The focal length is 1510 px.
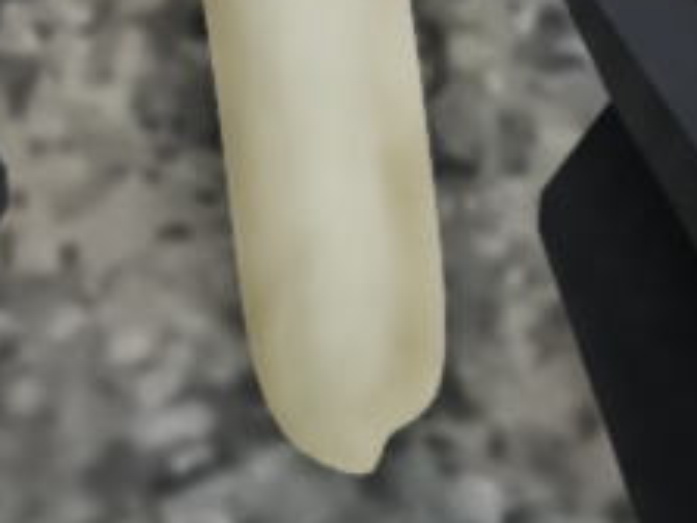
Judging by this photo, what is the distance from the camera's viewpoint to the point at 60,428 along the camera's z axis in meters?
0.194

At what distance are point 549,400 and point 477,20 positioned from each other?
53 millimetres

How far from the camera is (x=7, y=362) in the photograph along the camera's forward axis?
0.196 m

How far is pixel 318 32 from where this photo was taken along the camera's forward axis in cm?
18.1

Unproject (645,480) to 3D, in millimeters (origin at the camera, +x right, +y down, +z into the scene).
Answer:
(15, 11, 78)

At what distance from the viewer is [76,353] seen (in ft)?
0.643

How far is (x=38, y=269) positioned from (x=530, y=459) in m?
0.069

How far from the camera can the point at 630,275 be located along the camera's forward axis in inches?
3.65

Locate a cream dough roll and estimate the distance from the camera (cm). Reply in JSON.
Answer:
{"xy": [350, 129], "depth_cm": 17.9}

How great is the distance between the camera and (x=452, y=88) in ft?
0.673

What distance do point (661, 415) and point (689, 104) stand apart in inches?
0.65

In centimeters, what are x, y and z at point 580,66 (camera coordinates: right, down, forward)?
(3.2, -2.7, 20.6)

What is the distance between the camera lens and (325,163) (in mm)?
178

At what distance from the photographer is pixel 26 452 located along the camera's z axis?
0.634 ft
